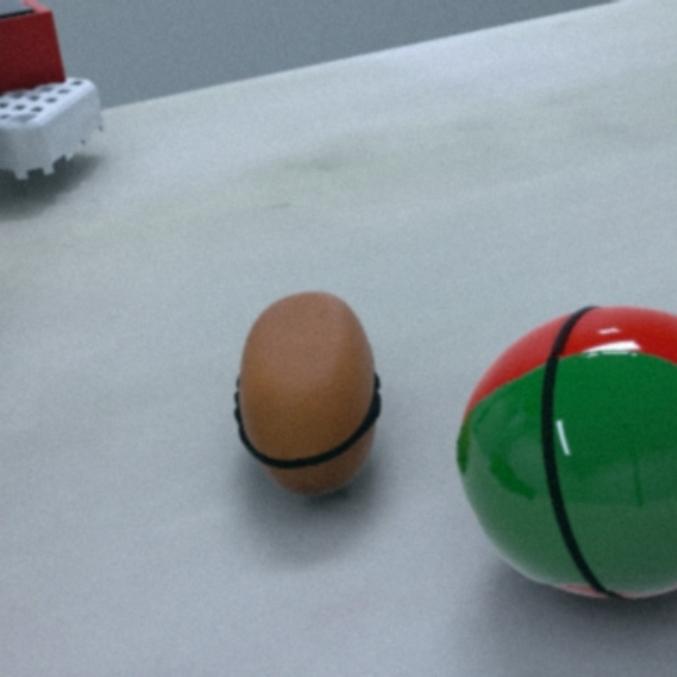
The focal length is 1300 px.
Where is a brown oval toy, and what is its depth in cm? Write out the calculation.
Pixel: (325, 369)
Edge pixels: (235, 393), (378, 393)
Apparent size = 378 - 235 = 143 px
Physical size ≈ 2.3 cm
Depth = focal length * physical size / apparent size = 1300 * 2.3 / 143 = 20.9 cm
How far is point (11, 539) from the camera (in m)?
0.208
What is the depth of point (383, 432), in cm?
22.4
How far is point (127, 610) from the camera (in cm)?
18.5
